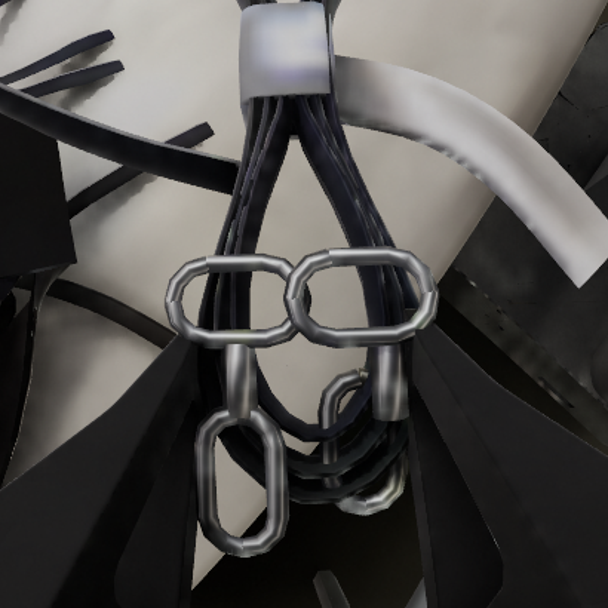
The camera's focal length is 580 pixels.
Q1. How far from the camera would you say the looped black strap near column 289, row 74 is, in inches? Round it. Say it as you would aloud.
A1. five inches

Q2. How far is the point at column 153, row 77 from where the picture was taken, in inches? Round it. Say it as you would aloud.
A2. ten inches

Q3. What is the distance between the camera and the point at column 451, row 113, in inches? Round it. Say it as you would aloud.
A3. five inches

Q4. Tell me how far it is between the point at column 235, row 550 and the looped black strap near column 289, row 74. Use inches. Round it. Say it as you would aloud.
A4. four inches

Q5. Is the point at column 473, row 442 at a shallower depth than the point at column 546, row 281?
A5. yes

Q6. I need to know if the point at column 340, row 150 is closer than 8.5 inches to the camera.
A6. yes

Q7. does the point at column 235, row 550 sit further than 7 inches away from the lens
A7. no

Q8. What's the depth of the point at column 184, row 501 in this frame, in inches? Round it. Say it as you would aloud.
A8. four inches

